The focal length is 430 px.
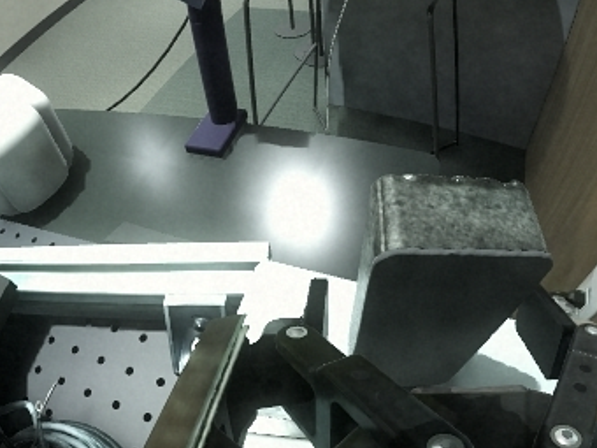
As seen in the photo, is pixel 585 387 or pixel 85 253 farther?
pixel 85 253

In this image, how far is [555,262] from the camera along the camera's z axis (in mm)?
781

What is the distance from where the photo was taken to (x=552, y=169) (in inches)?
38.19

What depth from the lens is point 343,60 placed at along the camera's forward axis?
1394mm

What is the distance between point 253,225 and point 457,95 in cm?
111.4

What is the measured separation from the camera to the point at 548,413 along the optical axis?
7.2 centimetres

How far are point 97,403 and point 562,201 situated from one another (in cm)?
93.6

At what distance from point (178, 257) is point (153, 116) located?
0.24 metres

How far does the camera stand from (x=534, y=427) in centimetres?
7.6

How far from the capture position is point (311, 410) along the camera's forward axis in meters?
0.12

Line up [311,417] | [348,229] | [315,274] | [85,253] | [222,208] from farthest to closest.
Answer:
[222,208], [348,229], [85,253], [315,274], [311,417]

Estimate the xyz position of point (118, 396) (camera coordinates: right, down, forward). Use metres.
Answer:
(-0.123, 0.112, 0.256)

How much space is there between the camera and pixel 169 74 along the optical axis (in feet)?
6.03

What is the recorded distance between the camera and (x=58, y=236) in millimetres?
343

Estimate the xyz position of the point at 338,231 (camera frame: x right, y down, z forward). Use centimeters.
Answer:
(3.1, 0.5, 33.5)

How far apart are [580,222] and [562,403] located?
77.4cm

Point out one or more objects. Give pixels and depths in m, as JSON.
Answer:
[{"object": "grey rectangular block", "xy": [413, 317], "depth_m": 0.134}, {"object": "white rounded container", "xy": [2, 111], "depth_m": 0.321}]

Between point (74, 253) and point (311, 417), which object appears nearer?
point (311, 417)
